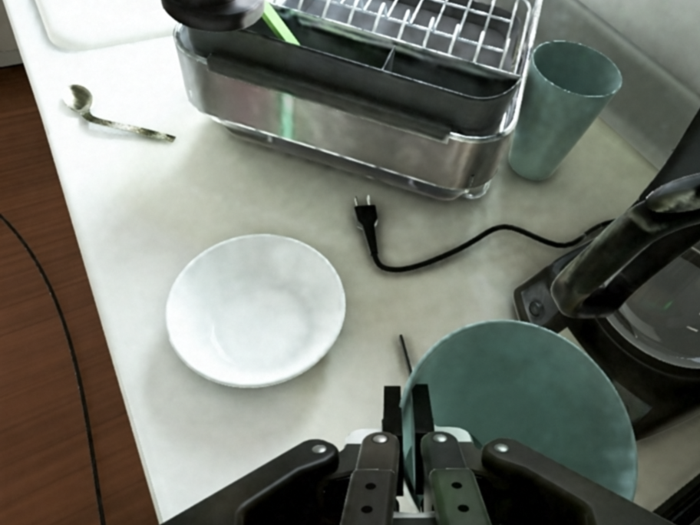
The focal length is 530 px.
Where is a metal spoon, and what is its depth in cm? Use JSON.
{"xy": [77, 94], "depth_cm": 57.7}
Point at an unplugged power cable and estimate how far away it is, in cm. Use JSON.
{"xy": [368, 216], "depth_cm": 51.6}
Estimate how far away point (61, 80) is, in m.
0.59
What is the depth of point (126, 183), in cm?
51.8
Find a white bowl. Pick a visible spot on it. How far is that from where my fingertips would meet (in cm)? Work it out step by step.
Where the fingertips would meet: pixel (406, 412), depth ≈ 21.2 cm
White bowl: pixel (230, 315), depth ≈ 44.3 cm
Forward = object depth - fingertip depth = 44.3 - 21.2 = 23.1 cm
Right of the fingertips ≈ -14.0 cm
Down from the fingertips ≈ -0.4 cm
Distance = sqrt(forward^2 + right^2 + down^2) = sqrt(23.1^2 + (-14.0)^2 + (-0.4)^2) = 27.0 cm
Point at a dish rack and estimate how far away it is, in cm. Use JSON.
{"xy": [401, 97], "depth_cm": 43.7}
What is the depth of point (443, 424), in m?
0.31
